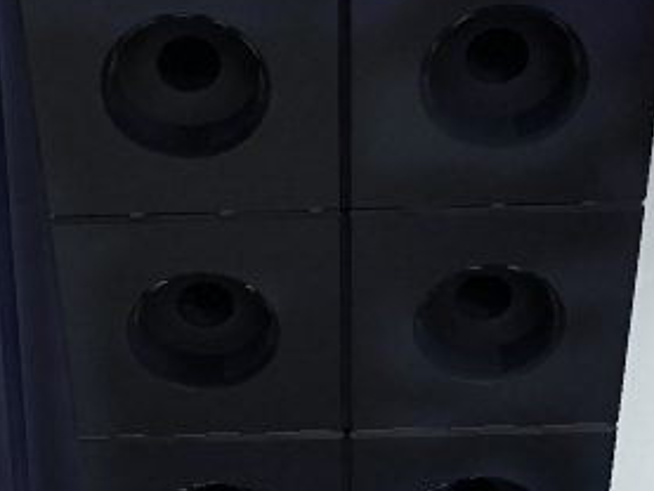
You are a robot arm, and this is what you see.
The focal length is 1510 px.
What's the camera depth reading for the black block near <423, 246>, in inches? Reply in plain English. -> The black block near <423, 246> has a depth from the camera of 4.0 inches.
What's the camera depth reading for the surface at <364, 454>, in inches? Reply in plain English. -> The surface at <364, 454> lies at roughly 4.3 inches from the camera.
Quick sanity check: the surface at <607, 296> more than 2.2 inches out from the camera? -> Yep
